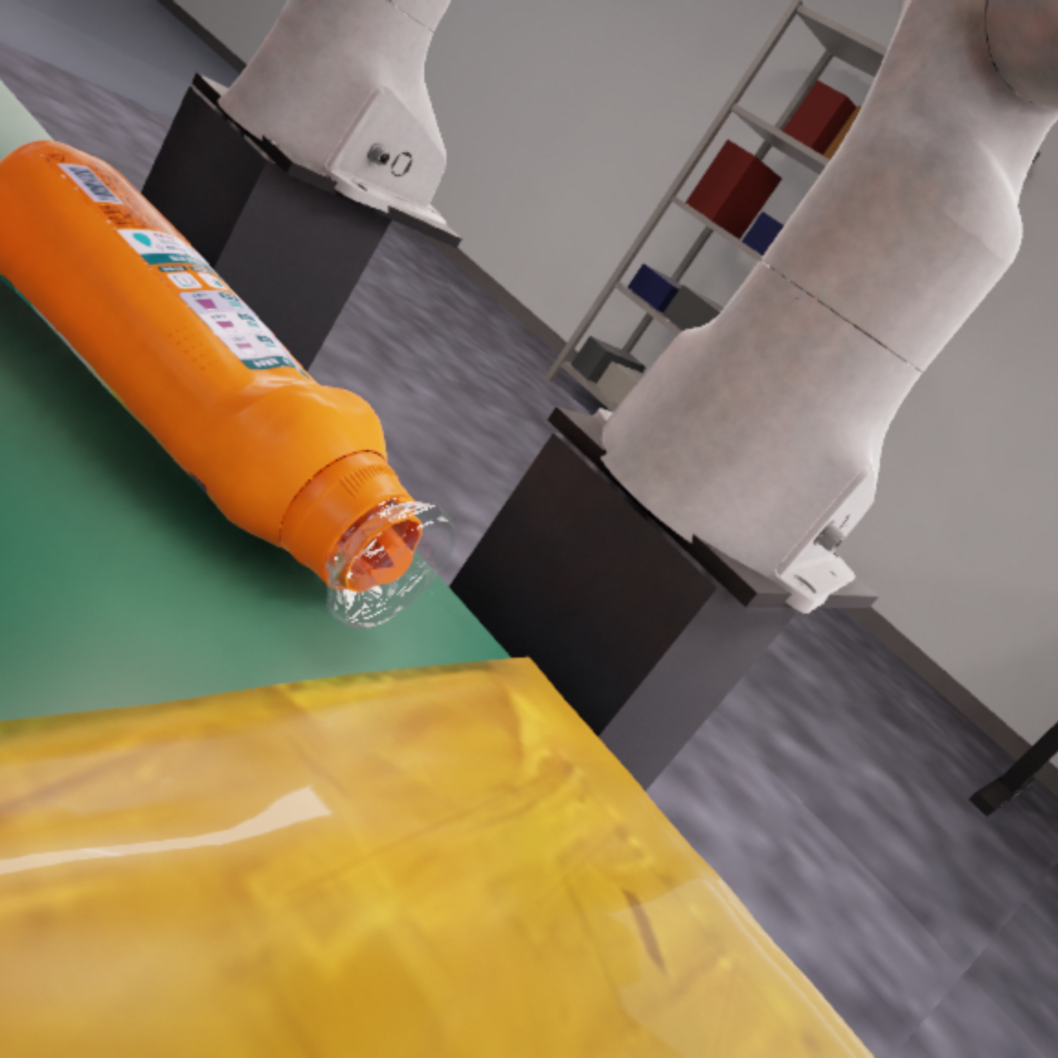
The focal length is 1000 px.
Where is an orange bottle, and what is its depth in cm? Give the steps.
Pixel: (35, 213)
Endpoints: (127, 411), (240, 298)
Size in the image = √((240 - 127)² + (411 - 298)²) = 160 px
Physical size ≈ 7.4 cm
Distance = focal length × physical size / size in the image = 1000 × 7.4 / 160 = 46.2 cm
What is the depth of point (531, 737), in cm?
43.1
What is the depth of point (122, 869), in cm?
26.1
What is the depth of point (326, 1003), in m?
0.263
